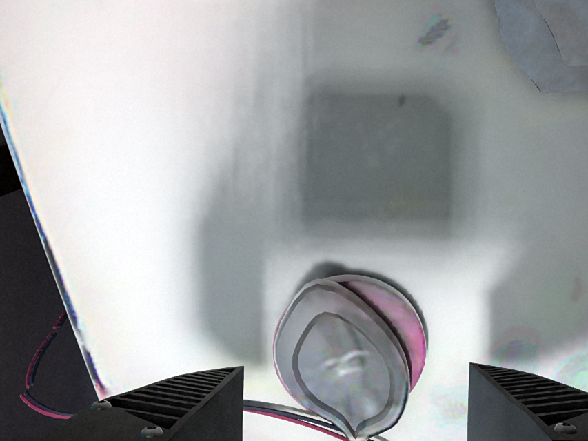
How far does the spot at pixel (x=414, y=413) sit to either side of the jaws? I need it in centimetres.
Right: 2.0 cm.
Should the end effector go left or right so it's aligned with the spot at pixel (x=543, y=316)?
Right.
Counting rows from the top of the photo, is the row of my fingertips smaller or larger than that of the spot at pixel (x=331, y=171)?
Larger.
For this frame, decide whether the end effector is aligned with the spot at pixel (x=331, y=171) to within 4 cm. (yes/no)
No.
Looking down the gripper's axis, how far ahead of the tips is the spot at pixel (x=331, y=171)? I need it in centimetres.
1.6 cm.
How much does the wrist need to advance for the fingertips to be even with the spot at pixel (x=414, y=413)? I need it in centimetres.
3.7 cm.
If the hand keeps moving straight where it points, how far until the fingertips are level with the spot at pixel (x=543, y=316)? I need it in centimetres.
2.8 cm.
